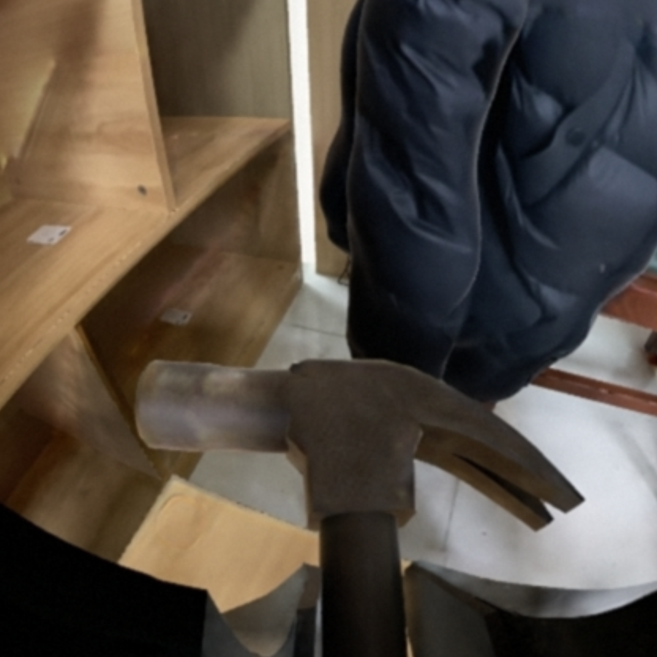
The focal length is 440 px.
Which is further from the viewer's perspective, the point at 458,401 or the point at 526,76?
the point at 526,76

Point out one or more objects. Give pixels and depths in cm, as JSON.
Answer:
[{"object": "hammer", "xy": [335, 428], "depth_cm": 11.3}]

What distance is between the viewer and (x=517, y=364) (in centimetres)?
43.6

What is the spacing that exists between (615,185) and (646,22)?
0.437ft

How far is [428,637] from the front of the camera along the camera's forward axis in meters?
0.074

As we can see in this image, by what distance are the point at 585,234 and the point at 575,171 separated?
0.062 m

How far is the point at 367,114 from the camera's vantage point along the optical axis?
285 millimetres

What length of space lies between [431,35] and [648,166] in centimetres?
21.0

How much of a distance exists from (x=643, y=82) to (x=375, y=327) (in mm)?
318

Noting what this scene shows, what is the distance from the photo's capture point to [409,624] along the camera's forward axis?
91mm

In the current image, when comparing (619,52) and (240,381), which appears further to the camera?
(619,52)

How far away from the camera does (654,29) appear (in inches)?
8.06

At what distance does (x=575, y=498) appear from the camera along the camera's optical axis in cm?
10.0

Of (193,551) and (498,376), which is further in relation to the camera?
(498,376)

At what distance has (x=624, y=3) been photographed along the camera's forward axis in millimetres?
199

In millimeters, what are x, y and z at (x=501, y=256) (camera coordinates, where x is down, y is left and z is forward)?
(-63, -156, 376)

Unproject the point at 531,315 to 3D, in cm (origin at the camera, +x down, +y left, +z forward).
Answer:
(-1.0, -19.3, 39.4)

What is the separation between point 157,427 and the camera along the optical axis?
0.114 metres
